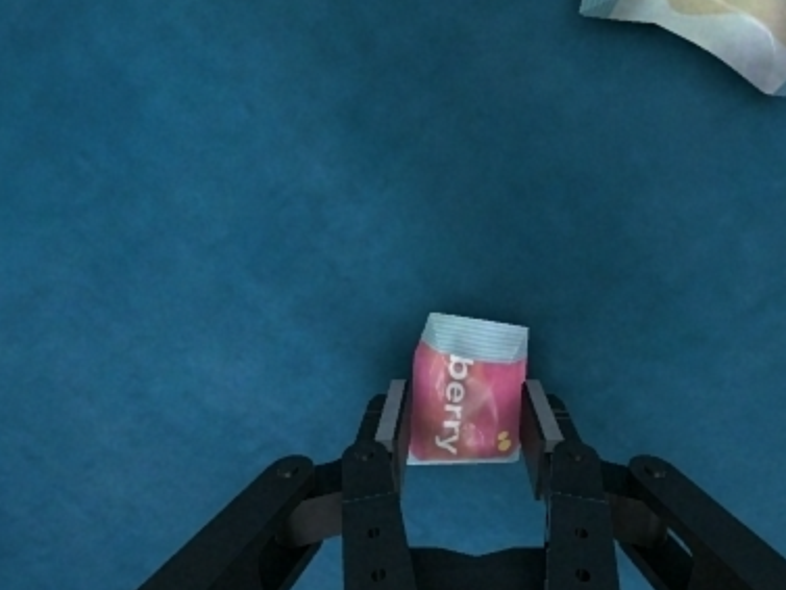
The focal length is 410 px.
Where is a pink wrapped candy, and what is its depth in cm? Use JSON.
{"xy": [474, 405], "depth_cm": 14.0}
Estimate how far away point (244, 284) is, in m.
0.15
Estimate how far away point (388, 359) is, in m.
0.16
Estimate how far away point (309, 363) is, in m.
0.16
